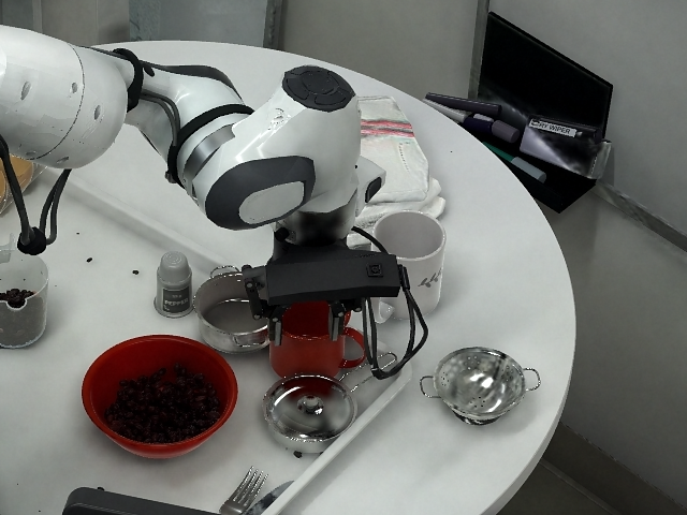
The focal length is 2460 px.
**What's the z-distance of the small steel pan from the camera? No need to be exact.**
2.6 m

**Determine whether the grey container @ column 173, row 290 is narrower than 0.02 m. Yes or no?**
no

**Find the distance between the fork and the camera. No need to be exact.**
2.5 m

